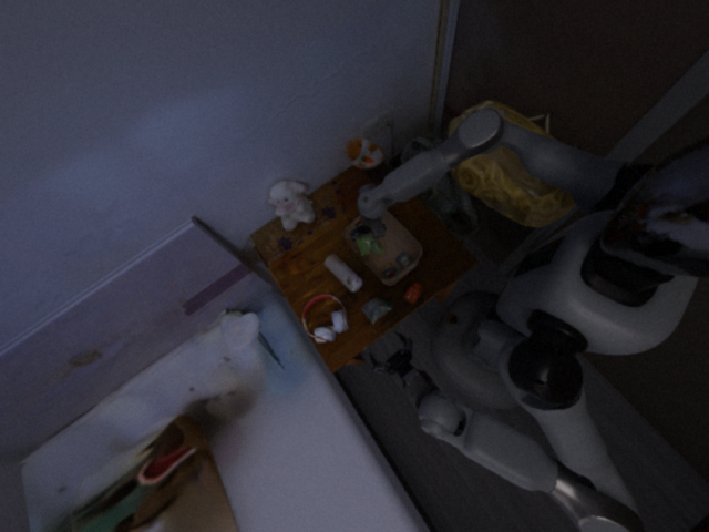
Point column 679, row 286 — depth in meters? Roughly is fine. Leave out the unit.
0.47

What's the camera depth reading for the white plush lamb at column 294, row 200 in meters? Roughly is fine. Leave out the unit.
1.21

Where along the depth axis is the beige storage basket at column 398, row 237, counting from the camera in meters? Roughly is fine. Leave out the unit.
1.22

